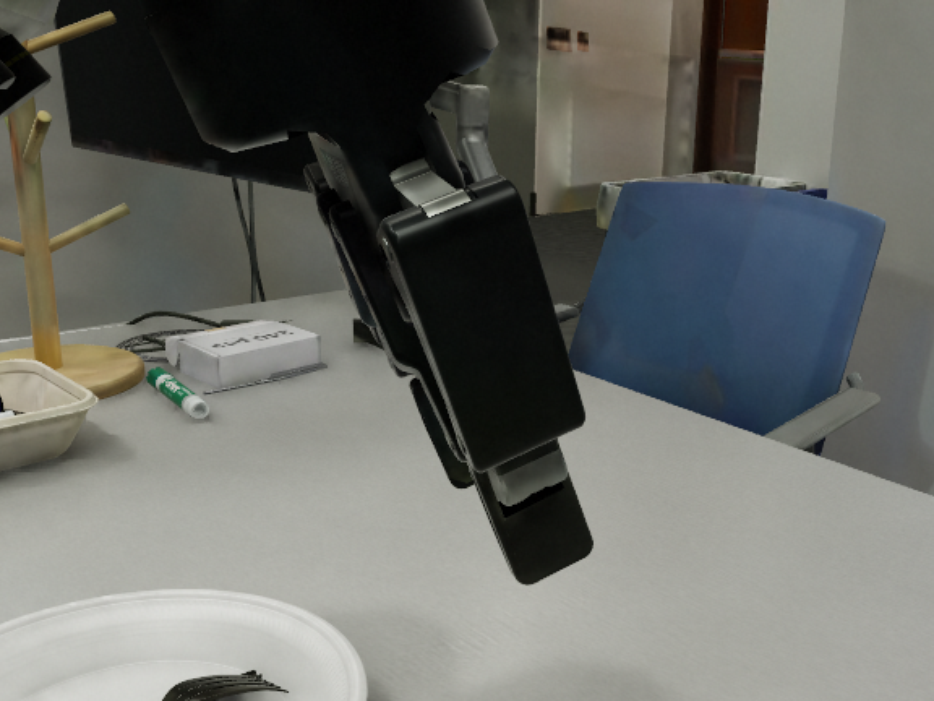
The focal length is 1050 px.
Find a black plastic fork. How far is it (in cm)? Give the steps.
Pixel: (234, 687)
Endpoints: (170, 688), (281, 688)
Size in pixels = 281 - 170 = 111 px
True size ≈ 5.3 cm
Distance from the camera = focal length · true size / size in pixels = 1050 · 5.3 / 111 = 50.1 cm
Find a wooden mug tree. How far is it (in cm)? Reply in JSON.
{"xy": [109, 372], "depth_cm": 100.2}
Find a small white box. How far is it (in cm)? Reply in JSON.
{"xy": [286, 351], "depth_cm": 105.9}
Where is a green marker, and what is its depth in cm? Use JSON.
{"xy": [179, 393], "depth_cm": 94.9}
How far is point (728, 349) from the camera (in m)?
1.489
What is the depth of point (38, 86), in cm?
25.5
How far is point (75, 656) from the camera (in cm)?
55.8
